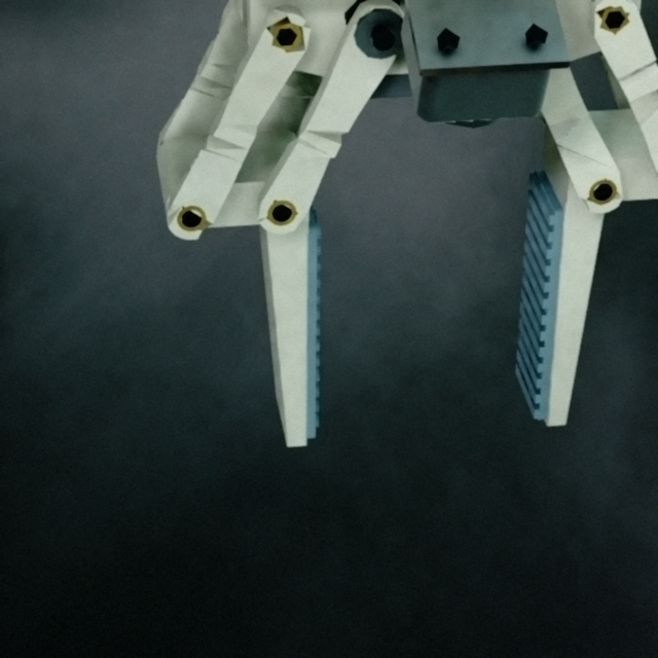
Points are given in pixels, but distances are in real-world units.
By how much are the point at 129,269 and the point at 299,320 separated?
0.29 m

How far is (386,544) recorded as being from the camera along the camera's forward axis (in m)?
0.68

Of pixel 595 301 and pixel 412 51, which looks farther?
pixel 595 301

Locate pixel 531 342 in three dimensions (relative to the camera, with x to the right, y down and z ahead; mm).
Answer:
(45, 3, 469)

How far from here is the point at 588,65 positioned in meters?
0.79

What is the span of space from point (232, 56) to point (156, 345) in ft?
0.94

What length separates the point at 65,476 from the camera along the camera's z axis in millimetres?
686

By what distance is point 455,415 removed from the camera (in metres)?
0.71

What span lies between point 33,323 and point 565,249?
30.8 cm

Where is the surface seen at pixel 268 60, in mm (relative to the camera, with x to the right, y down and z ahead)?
(-12, -52, 405)

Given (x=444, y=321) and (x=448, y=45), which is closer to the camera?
(x=448, y=45)

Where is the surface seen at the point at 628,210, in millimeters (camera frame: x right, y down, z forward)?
(108, -43, 754)

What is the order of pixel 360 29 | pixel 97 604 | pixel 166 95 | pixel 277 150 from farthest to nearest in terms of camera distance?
1. pixel 166 95
2. pixel 97 604
3. pixel 277 150
4. pixel 360 29

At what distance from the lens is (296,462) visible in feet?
2.28

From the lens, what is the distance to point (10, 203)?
2.419 feet

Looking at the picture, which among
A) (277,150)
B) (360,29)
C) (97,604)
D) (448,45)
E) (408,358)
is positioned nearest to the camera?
(448,45)

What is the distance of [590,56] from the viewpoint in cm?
78.9

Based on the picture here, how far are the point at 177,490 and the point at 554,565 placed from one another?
126mm

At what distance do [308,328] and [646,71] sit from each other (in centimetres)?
9.0

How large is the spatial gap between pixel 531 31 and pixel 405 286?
1.184ft

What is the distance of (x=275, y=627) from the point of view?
2.179 ft

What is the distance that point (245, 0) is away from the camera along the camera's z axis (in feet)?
1.38

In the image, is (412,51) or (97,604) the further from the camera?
(97,604)
